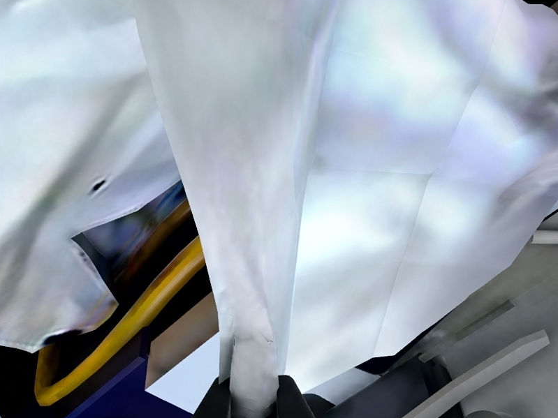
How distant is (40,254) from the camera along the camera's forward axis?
59.6 cm

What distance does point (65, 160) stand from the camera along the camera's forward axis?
521 mm

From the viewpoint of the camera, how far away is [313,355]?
14.46 inches

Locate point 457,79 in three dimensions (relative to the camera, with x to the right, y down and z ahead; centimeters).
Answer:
(10.1, -7.3, 35.8)

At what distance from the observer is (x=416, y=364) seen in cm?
52.6

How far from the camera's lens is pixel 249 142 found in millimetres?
150

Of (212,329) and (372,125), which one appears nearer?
(372,125)

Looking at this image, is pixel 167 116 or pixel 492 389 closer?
pixel 167 116

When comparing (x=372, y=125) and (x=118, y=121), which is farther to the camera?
(x=118, y=121)

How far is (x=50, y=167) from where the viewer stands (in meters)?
0.518

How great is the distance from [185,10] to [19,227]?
49.3 cm

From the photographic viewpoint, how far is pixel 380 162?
35.3 cm

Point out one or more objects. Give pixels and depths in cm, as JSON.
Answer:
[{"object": "sewing machine lever", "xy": [487, 371], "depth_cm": 45.0}]

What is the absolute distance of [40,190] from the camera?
53.1cm

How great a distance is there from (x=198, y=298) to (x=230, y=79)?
1.450m

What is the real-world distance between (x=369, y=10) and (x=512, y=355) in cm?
26.7

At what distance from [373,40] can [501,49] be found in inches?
3.65

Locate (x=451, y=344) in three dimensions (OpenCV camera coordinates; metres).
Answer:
(0.142, 0.112, 0.521)
